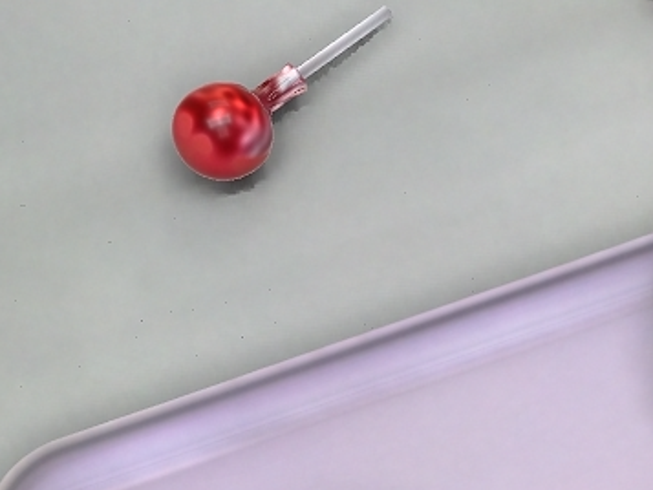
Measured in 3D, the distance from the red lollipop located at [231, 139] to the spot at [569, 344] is 11.0 centimetres.
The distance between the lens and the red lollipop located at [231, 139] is 117.0 centimetres.
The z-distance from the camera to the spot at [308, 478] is 115.5 centimetres.
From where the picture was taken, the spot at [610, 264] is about 116.6 centimetres away.
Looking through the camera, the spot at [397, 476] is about 115.5 centimetres away.
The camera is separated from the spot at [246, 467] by 115.7 centimetres.
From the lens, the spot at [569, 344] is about 116.8 centimetres away.
